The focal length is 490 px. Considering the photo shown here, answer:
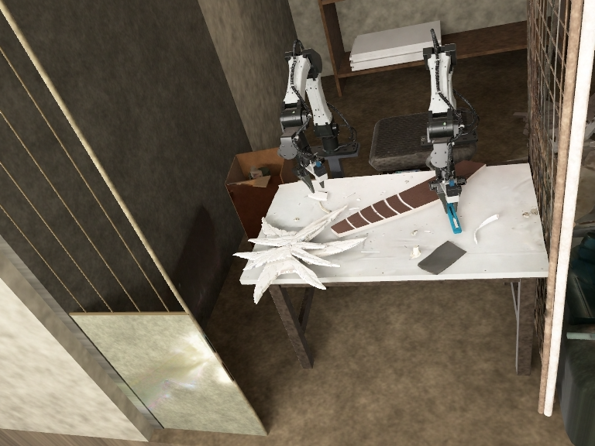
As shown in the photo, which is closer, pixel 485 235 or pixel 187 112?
pixel 485 235

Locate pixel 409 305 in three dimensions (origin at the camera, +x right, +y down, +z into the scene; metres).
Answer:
(0.443, 0.326, 1.944)

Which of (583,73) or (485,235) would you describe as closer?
(583,73)

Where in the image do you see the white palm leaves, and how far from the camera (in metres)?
[289,251], 1.470 metres

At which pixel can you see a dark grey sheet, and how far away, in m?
(452, 252), 1.361 m

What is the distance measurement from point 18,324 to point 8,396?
1.815 feet

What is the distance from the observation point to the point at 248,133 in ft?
8.880

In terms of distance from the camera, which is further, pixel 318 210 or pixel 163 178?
pixel 163 178

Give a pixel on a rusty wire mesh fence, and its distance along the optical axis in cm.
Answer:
(537, 75), 127.2 cm

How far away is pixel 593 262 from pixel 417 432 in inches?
28.92

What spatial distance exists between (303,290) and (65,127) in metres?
1.158

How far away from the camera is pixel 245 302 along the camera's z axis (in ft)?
7.182

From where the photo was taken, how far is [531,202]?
4.709 ft

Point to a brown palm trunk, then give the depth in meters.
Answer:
[427, 197], 1.547 meters

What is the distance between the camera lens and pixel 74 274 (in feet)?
4.706

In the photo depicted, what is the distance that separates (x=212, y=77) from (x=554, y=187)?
1.678 metres

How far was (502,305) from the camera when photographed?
1.834 metres

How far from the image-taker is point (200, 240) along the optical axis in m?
2.136

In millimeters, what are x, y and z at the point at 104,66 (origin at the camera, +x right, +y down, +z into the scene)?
(-633, -516, 1617)

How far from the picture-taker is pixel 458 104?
119.09 inches

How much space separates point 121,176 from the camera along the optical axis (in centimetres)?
166.0
